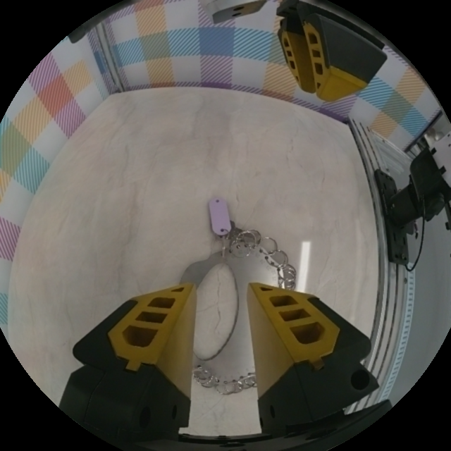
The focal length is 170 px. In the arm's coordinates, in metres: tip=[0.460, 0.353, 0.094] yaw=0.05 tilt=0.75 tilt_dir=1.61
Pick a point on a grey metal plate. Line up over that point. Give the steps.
Grey metal plate: at (247, 270)
Where the gripper would land: (220, 287)
Error right in the picture ~ 0.030 m
Error up in the picture ~ 0.019 m
Picture right, in the arm's axes = (cos(yaw), sin(yaw)) = (cos(0.05), sin(0.05)) = (0.999, 0.050)
Picture up, in the arm's axes = (-sin(yaw), cos(yaw)) = (-0.050, 0.999)
Move = error right * picture right + error up * picture up = 0.030 * (0.999, 0.050) + 0.019 * (-0.050, 0.999) = (0.029, 0.020) m
New position = tip + move = (0.460, 0.353) + (0.029, 0.020) = (0.489, 0.373) m
Distance to move = sqrt(0.029**2 + 0.020**2) = 0.035 m
Lined up before the move (within 0.02 m)? 0.035 >= 0.02, so no
